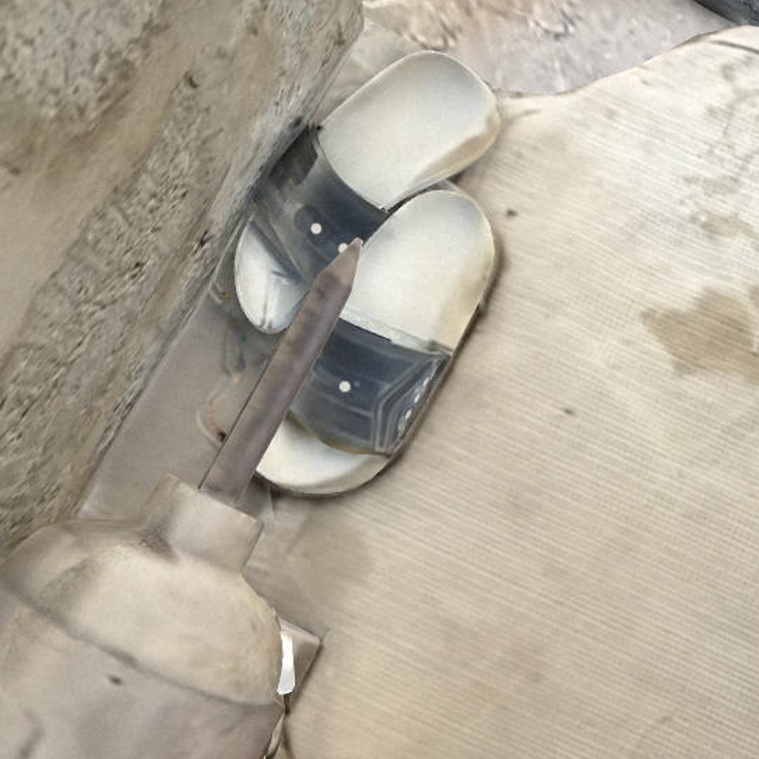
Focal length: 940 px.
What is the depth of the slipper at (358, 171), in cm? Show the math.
Actual size ≈ 22.4 cm
Opposite edges: (235, 279), (473, 71)
Size in the image = sqrt((473 - 235)^2 + (279 - 71)^2) = 316 px
Distance = focal length * actual size / size in the image = 940 * 22.4 / 316 = 66.6 cm
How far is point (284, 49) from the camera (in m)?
0.561
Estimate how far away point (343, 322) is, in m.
0.595
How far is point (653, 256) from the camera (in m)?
0.679
